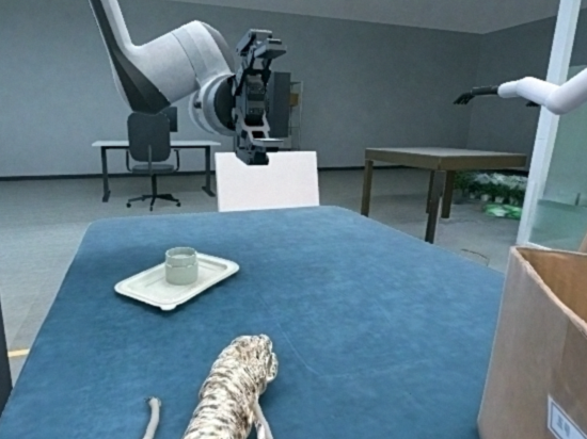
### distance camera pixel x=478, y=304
55 cm

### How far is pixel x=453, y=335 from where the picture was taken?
47 cm

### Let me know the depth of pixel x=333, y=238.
80 cm

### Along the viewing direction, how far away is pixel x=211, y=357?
37 cm

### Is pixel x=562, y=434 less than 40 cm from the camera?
yes

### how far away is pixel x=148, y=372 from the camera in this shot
34 cm

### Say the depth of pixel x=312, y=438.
30 cm

